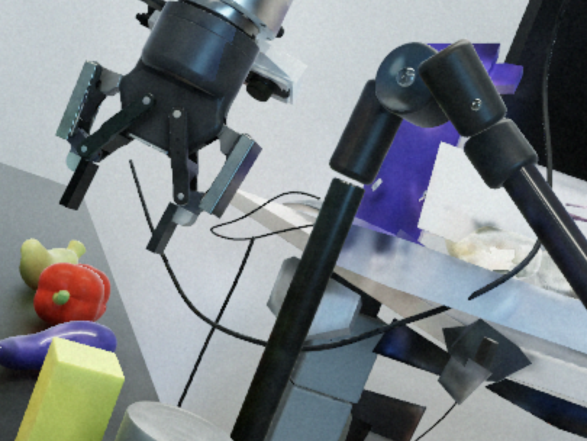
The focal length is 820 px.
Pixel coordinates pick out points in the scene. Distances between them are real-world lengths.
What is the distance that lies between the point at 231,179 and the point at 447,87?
24.2 cm

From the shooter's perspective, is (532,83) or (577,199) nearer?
(577,199)

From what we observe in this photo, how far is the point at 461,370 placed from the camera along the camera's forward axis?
0.512 meters

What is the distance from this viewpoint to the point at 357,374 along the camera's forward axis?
0.754 meters

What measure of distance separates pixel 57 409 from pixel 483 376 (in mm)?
269

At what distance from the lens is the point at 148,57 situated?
56.1 cm

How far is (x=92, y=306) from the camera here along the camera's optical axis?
0.558m

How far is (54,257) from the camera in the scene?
0.631 metres

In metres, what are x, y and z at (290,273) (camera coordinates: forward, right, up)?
(0.791, -0.004, -0.051)

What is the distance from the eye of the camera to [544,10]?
37.19 inches

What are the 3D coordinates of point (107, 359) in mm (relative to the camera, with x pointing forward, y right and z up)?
(345, -80, -59)

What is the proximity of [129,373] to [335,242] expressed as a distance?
21.6 cm

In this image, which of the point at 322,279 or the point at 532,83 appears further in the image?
the point at 532,83

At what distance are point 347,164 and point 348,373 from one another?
1.340 feet

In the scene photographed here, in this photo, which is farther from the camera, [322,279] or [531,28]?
[531,28]

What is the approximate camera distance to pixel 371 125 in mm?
376

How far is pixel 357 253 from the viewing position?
0.523 meters

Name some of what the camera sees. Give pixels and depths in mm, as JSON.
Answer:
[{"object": "yellow block", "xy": [65, 398], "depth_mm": 323}, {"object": "red toy pepper", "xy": [80, 295], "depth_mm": 551}]
